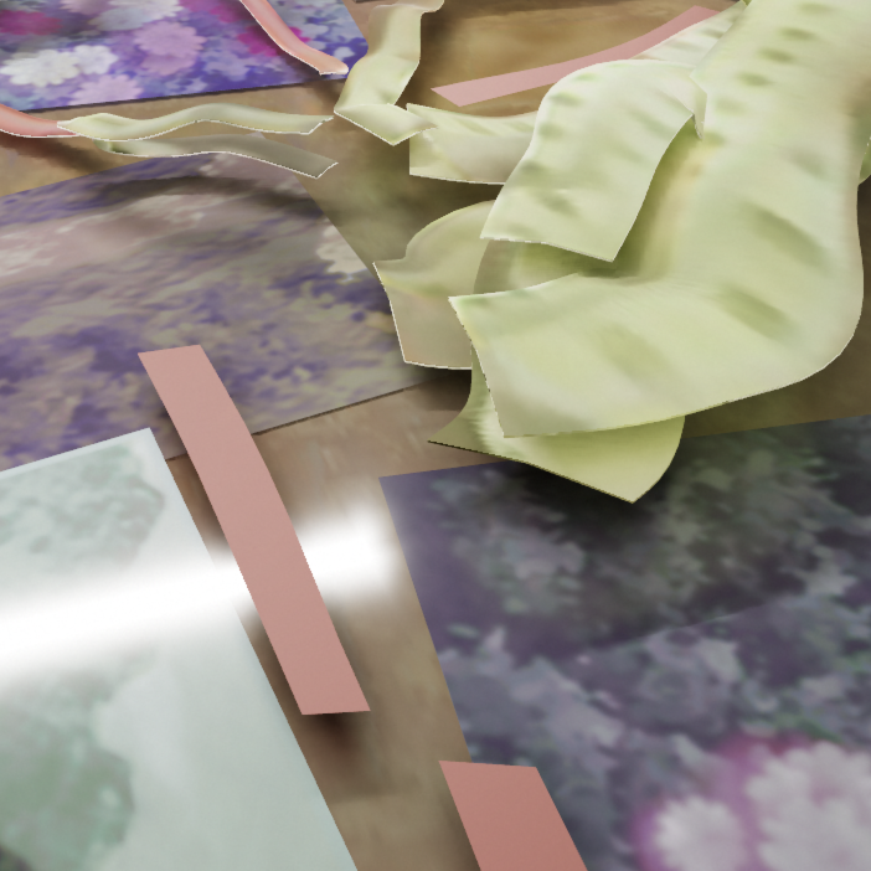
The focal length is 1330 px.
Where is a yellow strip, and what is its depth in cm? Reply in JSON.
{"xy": [581, 349], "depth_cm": 19.6}
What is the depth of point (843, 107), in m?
0.25
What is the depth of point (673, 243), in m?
0.22
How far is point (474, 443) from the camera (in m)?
0.20
